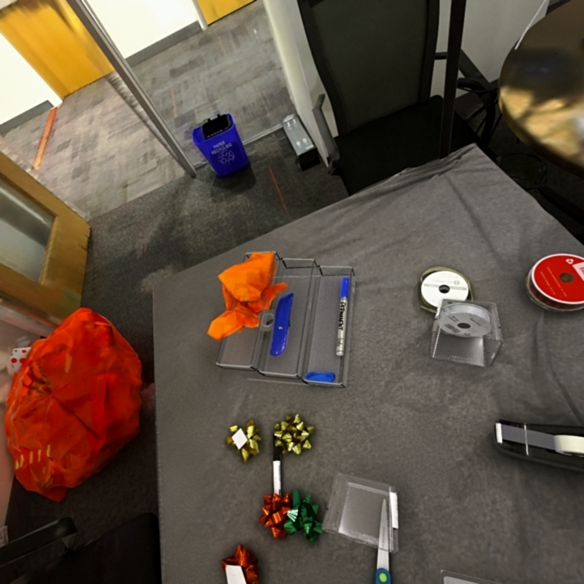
Question: am i right that the black tape dispenser at (x=522, y=441) is further from camera than the plaid ribbon spool at (x=547, y=275)
True or false?
Answer: false

Question: The red gift bow at (x=276, y=521) closer than 800 millimetres to the lens? True or false?
Answer: true

Question: Checking: how far is the orange bag at (x=88, y=418) from my camera right now, in mm? Use a full sentence.
Answer: The distance between the lens and the orange bag at (x=88, y=418) is 1227 millimetres.

Question: The red gift bow at (x=276, y=521) and the plaid ribbon spool at (x=547, y=275): distance, in mm? Use a full sentence.
Answer: Measured point to point, the red gift bow at (x=276, y=521) and the plaid ribbon spool at (x=547, y=275) are 607 millimetres apart.

Question: how far away is the spot at pixel (x=414, y=133) from the camera in this shot
Answer in mm. Use a full sentence.
Answer: From the lens, the spot at pixel (x=414, y=133) is about 1268 millimetres away.

Question: Depth of the spot at pixel (x=389, y=157) from the viewer, in mm? Use a full sentence.
Answer: Measured from the camera, the spot at pixel (x=389, y=157) is 1248 millimetres away.

Question: Quick one: depth of the spot at pixel (x=78, y=518), in mm? Use a full sentence.
Answer: The spot at pixel (x=78, y=518) is at a depth of 1398 millimetres.

